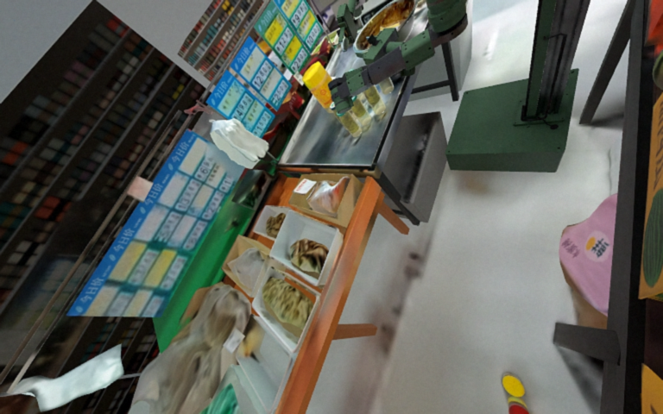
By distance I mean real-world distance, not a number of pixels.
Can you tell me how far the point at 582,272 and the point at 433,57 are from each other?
1606 mm

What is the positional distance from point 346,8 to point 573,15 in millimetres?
895

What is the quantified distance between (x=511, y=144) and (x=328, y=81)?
1.07m

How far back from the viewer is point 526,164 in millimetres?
1101

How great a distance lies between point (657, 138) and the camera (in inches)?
16.65

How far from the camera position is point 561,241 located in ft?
2.77

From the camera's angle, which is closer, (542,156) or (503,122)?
(542,156)

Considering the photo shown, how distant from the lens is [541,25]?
72.4 centimetres

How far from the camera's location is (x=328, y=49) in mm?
1653

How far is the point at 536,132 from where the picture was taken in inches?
40.85

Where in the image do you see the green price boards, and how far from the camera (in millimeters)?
[277, 26], 1266 millimeters

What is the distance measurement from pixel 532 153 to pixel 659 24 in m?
0.59

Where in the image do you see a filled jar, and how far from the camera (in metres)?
(349, 117), 0.998 metres

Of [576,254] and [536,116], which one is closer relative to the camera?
[576,254]

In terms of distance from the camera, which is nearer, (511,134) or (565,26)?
(565,26)

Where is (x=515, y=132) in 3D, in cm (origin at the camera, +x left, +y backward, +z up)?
(-100.1, -109.5, 40.6)

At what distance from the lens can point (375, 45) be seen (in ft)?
2.95

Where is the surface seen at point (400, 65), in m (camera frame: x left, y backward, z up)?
(-0.224, -0.657, 0.463)

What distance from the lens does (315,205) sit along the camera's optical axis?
994mm
